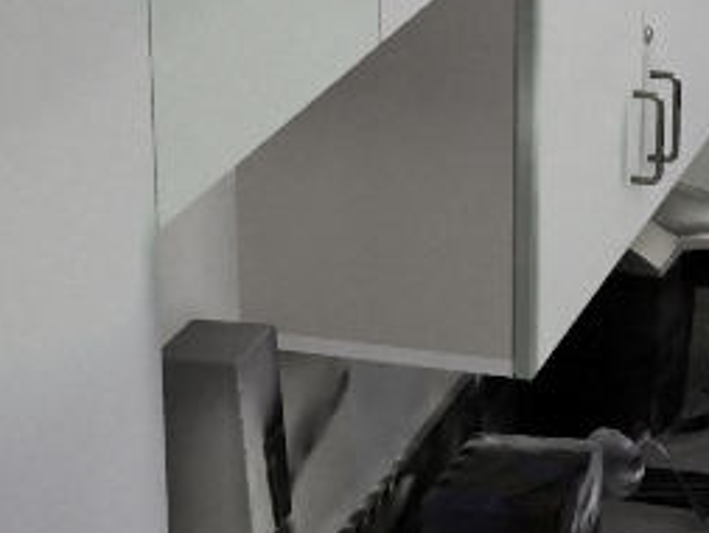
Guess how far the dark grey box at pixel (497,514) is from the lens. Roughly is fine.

342 centimetres

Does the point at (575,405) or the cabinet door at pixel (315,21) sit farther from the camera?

the point at (575,405)

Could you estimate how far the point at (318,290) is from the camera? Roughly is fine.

298 centimetres

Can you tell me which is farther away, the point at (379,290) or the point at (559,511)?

the point at (559,511)

